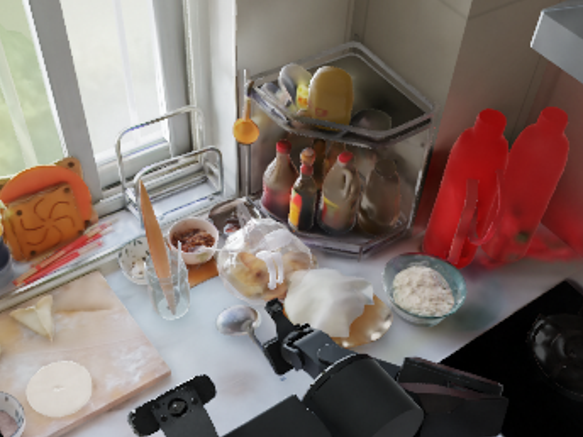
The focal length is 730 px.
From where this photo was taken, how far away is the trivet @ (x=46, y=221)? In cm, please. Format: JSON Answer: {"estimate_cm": 160}
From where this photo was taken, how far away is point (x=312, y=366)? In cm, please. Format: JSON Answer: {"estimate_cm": 127}
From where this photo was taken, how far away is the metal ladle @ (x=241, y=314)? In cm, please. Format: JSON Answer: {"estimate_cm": 156}
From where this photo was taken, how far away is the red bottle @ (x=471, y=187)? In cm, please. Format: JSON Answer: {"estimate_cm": 152}
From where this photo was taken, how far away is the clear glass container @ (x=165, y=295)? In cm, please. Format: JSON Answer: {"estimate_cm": 151}
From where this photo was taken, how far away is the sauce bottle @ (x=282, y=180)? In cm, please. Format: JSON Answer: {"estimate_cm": 169}
